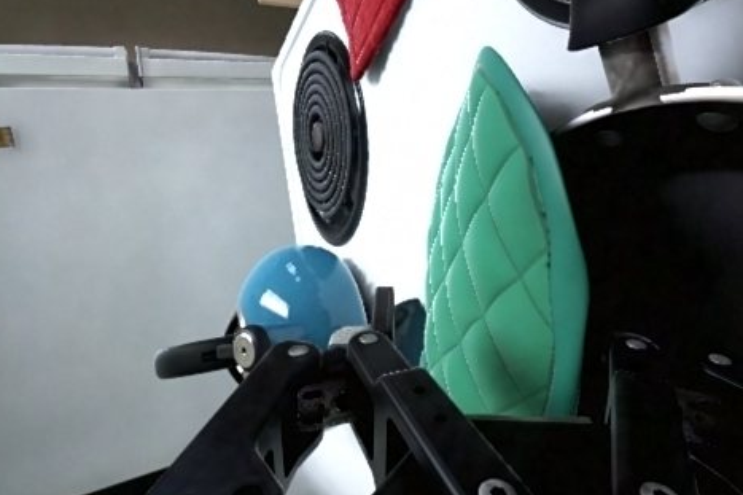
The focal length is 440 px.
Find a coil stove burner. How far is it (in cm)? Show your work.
Pixel: (336, 139)
Edges: (322, 52), (322, 219)
Size in pixels = 219 - 52 = 167 px
True size: about 18.7 cm
Distance from the camera = focal length * true size / size in pixels = 440 * 18.7 / 167 = 49.3 cm
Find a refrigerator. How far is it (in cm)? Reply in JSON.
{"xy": [220, 64], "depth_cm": 87.3}
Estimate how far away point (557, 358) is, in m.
0.14
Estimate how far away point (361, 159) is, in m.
0.42
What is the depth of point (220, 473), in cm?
7.5
